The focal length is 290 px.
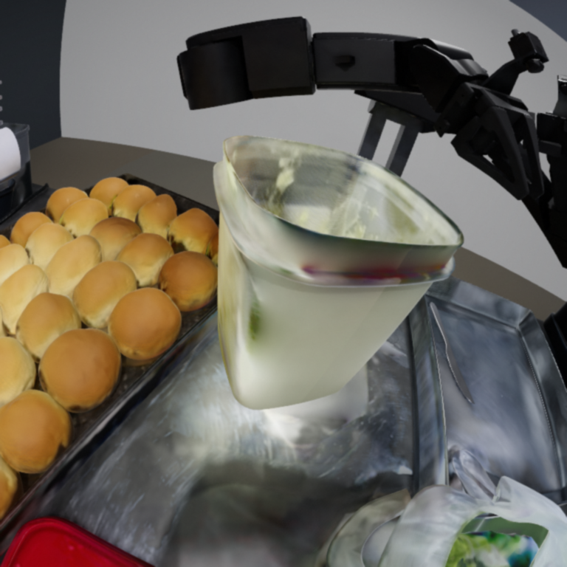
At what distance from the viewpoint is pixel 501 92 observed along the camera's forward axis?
0.182 m

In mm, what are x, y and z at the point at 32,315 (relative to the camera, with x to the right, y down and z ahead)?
(-253, 32, 217)

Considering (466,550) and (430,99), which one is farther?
(430,99)

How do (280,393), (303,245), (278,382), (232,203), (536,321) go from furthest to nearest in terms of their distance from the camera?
(536,321)
(280,393)
(278,382)
(232,203)
(303,245)

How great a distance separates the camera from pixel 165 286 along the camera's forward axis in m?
0.324

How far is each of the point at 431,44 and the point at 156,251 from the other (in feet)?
1.332

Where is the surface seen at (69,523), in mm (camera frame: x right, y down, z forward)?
(-178, 199, 135)

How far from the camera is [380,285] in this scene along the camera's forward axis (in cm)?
15.1

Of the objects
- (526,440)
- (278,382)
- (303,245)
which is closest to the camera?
(303,245)

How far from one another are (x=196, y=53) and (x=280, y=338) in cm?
34.3

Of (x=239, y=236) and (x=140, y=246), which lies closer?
(x=239, y=236)

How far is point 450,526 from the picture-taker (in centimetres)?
14.9

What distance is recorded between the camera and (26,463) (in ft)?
0.459

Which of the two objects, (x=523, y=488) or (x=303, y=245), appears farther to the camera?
(x=523, y=488)

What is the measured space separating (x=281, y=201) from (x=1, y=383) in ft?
1.100

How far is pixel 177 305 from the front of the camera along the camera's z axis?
32.9 centimetres

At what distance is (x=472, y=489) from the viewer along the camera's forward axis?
0.618 ft

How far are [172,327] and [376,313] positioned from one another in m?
0.206

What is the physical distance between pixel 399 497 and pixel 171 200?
0.494m

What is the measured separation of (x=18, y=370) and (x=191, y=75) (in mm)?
387

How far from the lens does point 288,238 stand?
132mm

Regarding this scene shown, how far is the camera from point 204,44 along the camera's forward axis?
0.266m

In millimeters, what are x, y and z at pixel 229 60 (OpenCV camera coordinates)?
(-66, -274, 281)
